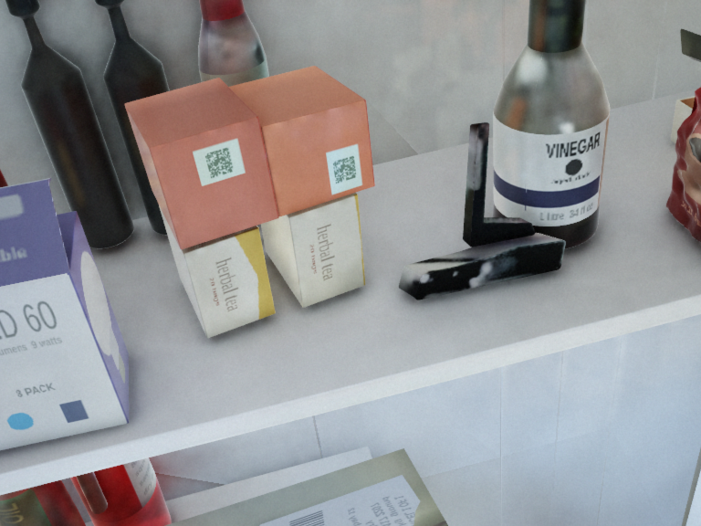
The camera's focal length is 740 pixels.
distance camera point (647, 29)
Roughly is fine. roughly 30 inches
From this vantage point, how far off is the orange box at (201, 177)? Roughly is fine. roughly 19 inches
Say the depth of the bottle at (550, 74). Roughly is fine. roughly 21 inches
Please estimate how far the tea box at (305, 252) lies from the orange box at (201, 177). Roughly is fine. roughly 4 inches
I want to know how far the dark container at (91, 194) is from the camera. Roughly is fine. roughly 26 inches
